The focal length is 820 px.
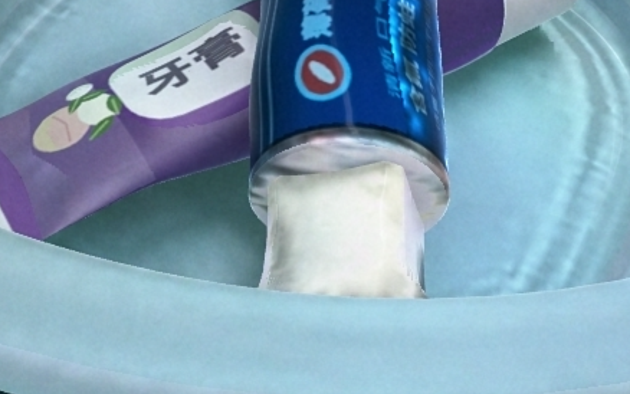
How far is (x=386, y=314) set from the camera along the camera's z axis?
0.260 ft

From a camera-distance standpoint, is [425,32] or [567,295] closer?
[567,295]

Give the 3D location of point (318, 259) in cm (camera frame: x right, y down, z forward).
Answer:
(0.1, 1.0, 12.9)

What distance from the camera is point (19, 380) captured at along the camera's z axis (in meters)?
0.077

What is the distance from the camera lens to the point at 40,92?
21.7 cm

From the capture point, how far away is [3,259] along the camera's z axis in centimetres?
7.9

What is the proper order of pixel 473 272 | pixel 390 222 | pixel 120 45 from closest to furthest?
pixel 390 222 → pixel 473 272 → pixel 120 45

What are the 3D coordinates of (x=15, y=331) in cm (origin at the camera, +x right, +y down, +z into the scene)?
(-2.7, 1.2, 7.5)

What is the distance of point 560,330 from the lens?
7.9 centimetres

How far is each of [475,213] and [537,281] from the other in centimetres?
2.3

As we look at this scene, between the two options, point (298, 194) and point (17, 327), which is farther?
point (298, 194)

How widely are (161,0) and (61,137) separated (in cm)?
7.5

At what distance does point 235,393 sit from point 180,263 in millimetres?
116

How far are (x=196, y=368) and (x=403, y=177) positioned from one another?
6.9 cm

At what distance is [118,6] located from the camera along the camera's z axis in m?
0.239

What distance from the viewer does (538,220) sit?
0.202m

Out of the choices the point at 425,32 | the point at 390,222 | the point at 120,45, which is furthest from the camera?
the point at 120,45

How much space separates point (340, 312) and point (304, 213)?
0.057 metres

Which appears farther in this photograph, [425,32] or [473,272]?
[473,272]

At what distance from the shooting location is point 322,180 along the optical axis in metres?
0.137

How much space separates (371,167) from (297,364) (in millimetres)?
65

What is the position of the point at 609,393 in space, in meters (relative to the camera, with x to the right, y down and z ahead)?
(0.028, 0.019, 0.077)

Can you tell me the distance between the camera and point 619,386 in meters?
0.077
